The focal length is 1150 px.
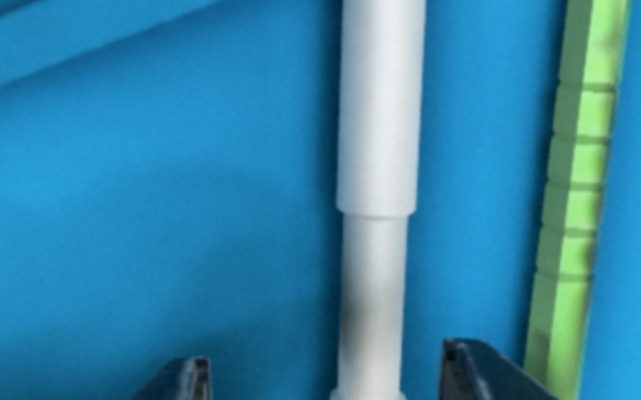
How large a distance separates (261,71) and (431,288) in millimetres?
31

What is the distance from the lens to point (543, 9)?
124 millimetres

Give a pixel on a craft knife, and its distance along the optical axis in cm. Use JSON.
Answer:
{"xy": [388, 59], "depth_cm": 11.5}

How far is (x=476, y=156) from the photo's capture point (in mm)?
127

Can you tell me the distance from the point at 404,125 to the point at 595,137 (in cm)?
2.1

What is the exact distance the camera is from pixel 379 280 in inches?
4.77

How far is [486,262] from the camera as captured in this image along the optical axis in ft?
0.427

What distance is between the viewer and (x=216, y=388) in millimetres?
130

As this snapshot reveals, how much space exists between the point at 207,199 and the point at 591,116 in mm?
41

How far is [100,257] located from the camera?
12.6 cm

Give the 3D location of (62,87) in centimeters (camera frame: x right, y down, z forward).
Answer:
(-2.7, -1.2, 12.1)

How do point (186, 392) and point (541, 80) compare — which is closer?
point (186, 392)

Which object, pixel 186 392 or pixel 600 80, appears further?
pixel 600 80

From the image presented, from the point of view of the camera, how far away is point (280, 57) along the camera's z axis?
0.123 meters

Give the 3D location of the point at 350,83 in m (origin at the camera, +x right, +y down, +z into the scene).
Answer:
(0.003, -0.012, 0.117)

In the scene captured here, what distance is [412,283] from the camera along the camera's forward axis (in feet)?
0.426
